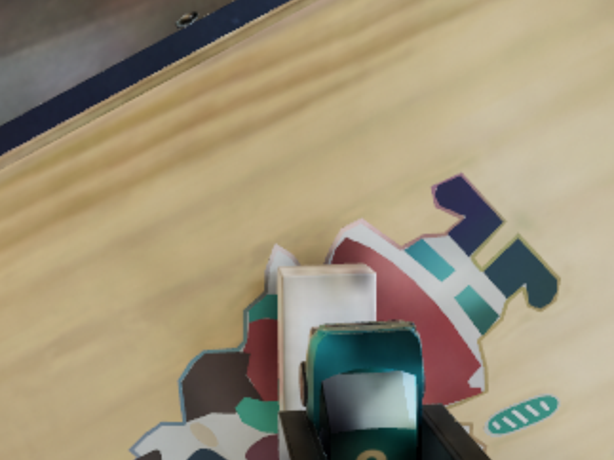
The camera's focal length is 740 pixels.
**Does the spot at (244, 132) lie beyond 0.11 m of the camera? Yes or no?**
Yes

**What depth would a depth sensor at the camera report for the spot at (305, 384)?**
0.153 m

**If I'm looking through this camera, how far away is the spot at (333, 124)?**
0.201 m

**What's the distance to the spot at (230, 301) from the camera position?**
0.204 m

